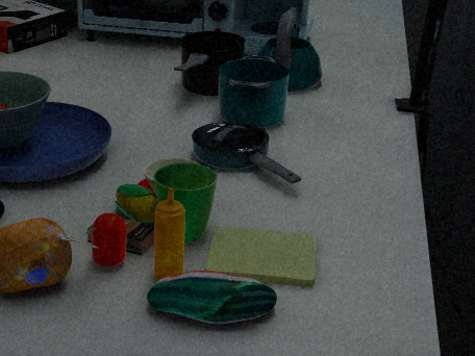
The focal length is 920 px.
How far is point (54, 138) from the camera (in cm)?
142.3
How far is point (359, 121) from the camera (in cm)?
149.7
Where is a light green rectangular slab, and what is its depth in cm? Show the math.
Location: (275, 256)
Opposite edges: (209, 250), (316, 261)
Apparent span = sqrt((316 - 209)**2 + (261 - 250)**2) = 108 px
Real span ~ 12.6 cm
Depth = focal length * real span / apparent span = 920 * 12.6 / 108 = 107.3 cm
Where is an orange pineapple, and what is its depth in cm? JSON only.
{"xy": [16, 249], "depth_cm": 100.4}
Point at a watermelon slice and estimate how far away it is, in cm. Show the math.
Location: (238, 299)
Opposite edges: (154, 285), (270, 309)
Apparent span = sqrt((270 - 154)**2 + (309 - 285)**2) = 118 px
Real span ~ 12.7 cm
Depth = focal length * real span / apparent span = 920 * 12.7 / 118 = 99.0 cm
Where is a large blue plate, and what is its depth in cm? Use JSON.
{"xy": [84, 142], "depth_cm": 141.2}
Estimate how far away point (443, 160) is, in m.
2.603
